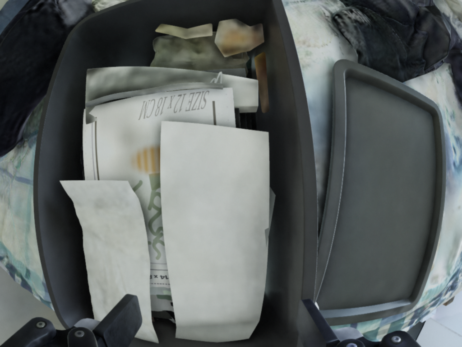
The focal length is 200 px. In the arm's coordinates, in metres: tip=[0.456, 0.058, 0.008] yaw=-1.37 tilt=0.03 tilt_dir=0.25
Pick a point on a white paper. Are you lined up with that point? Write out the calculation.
White paper: pixel (128, 257)
Where the gripper would land: (222, 271)
Gap right in the picture: about -0.080 m
Gap up in the picture: about 0.008 m
Picture right, in the arm's axes = (cos(yaw), sin(yaw)) = (cos(-1.37), sin(-1.37)) = (0.199, -0.980)
Picture up, in the arm's axes = (-sin(yaw), cos(yaw)) = (0.980, 0.199)
Move = gap right * picture right + gap up * picture up = -0.080 * (0.199, -0.980) + 0.008 * (0.980, 0.199) = (-0.008, 0.080) m
Goal = tip + move = (0.456, 0.058) + (-0.008, 0.080) = (0.448, 0.138) m
Length of the move = sqrt((-0.008)^2 + 0.080^2) = 0.080 m
Lined up (within 0.02 m)? 0.080 >= 0.02, so no
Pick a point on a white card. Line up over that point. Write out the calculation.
White card: pixel (199, 173)
Where the gripper would land: (222, 271)
Gap right in the picture: about -0.014 m
Gap up in the picture: about 0.079 m
Picture right, in the arm's axes = (cos(yaw), sin(yaw)) = (cos(-1.37), sin(-1.37)) = (0.199, -0.980)
Picture up, in the arm's axes = (-sin(yaw), cos(yaw)) = (0.980, 0.199)
Move = gap right * picture right + gap up * picture up = -0.014 * (0.199, -0.980) + 0.079 * (0.980, 0.199) = (0.075, 0.029) m
Goal = tip + move = (0.456, 0.058) + (0.075, 0.029) = (0.531, 0.087) m
Length of the move = sqrt(0.075^2 + 0.029^2) = 0.080 m
Lined up already (within 0.02 m)? 0.080 >= 0.02, so no
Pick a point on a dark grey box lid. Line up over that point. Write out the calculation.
Dark grey box lid: pixel (409, 166)
Where the gripper would land: (222, 271)
Gap right in the picture: about 0.277 m
Gap up in the picture: about 0.095 m
Picture right, in the arm's axes = (cos(yaw), sin(yaw)) = (cos(-1.37), sin(-1.37)) = (0.199, -0.980)
Picture up, in the arm's axes = (-sin(yaw), cos(yaw)) = (0.980, 0.199)
Move = gap right * picture right + gap up * picture up = 0.277 * (0.199, -0.980) + 0.095 * (0.980, 0.199) = (0.148, -0.253) m
Goal = tip + move = (0.456, 0.058) + (0.148, -0.253) = (0.604, -0.195) m
Length of the move = sqrt(0.148^2 + (-0.253)^2) = 0.293 m
Lined up already (within 0.02 m)? 0.293 >= 0.02, so no
